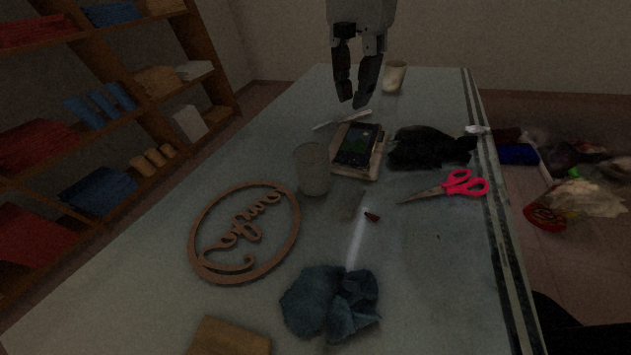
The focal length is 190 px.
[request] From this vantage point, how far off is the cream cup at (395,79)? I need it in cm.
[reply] 58.2cm
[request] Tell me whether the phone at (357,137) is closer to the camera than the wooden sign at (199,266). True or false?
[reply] False
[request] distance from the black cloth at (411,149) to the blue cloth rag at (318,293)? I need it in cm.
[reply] 32.4cm
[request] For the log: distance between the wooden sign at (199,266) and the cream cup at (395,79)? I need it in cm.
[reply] 68.7cm
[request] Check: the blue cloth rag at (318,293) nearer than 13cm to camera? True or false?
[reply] False
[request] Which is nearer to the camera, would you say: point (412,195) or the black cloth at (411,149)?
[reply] Point (412,195)
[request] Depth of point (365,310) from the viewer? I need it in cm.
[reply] 22.9cm
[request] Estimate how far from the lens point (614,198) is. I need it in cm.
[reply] 82.8cm
